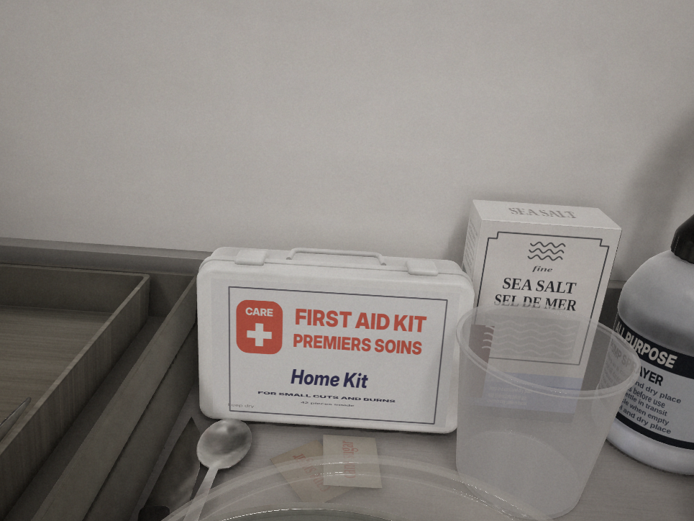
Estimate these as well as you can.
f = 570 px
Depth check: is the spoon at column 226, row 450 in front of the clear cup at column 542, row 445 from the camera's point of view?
no
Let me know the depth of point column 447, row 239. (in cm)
49.1
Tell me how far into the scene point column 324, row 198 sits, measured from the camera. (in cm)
48.2
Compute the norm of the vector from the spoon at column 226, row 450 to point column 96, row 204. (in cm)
24.1
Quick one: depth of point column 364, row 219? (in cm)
48.7
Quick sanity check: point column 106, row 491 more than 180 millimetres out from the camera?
yes
